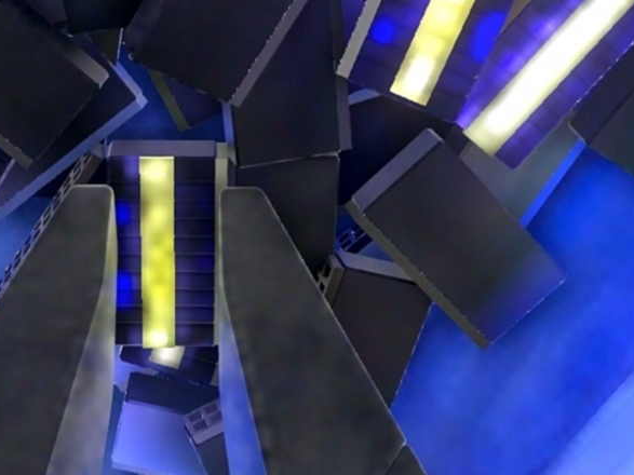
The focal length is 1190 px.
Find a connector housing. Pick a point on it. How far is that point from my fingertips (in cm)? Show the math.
Where the fingertips would meet: at (155, 220), depth ≈ 12.0 cm
Connector housing: at (383, 269), depth ≈ 12.5 cm
Forward = object depth − fingertip depth = 12.5 − 12.0 = 0.5 cm
Right of the fingertips ≈ 2.4 cm
Down from the fingertips ≈ 0.5 cm
Straight-line distance = √(forward² + right² + down²) = √(0.5² + 2.4² + 0.5²) = 2.5 cm
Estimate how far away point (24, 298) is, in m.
0.101
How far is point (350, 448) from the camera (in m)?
0.087
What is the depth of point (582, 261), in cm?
13.0
